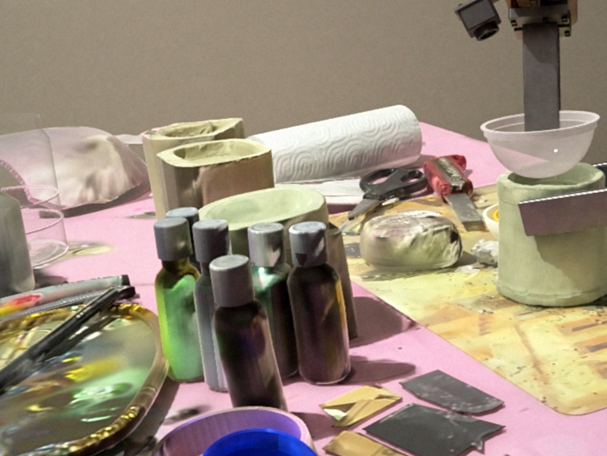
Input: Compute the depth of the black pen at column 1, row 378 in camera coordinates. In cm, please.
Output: 59.2 cm
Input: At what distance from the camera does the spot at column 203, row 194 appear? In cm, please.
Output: 75.9 cm
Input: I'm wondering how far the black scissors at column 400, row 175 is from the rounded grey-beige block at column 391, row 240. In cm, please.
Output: 25.8 cm
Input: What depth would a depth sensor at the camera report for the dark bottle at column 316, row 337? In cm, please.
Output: 56.9 cm
